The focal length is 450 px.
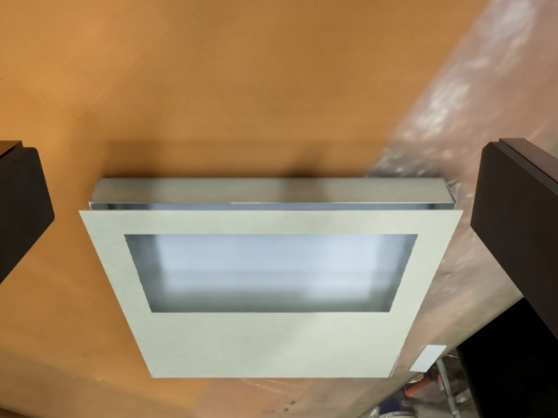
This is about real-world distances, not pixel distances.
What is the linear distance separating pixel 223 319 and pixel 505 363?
47.0cm

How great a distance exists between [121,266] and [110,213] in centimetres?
3.0

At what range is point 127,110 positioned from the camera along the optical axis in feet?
0.495

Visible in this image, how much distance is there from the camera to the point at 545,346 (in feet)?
1.664

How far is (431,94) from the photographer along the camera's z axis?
149mm

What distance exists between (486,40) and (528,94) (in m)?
0.027

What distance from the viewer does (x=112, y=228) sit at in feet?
0.515

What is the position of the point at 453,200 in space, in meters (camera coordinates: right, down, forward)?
(0.063, -0.003, 0.163)

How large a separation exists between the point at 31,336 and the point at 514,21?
0.265 metres

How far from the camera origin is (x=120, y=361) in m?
0.264

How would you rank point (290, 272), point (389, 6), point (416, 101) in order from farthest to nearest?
point (290, 272) > point (416, 101) > point (389, 6)

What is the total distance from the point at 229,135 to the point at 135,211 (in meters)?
0.042

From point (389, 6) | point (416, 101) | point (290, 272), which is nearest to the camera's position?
point (389, 6)

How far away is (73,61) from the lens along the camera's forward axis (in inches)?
5.46

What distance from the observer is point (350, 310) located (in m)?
0.228

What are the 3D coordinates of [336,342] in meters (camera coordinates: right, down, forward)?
(0.028, 0.065, 0.220)

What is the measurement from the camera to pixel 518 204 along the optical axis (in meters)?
0.066

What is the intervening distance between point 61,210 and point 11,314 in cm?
8.9

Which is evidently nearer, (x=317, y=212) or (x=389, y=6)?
(x=389, y=6)

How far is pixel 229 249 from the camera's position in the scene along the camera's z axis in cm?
19.6

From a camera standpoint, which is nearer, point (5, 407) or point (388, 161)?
point (388, 161)

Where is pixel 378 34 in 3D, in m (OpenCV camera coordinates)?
(0.030, -0.053, 0.135)

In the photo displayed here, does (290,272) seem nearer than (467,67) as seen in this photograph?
No
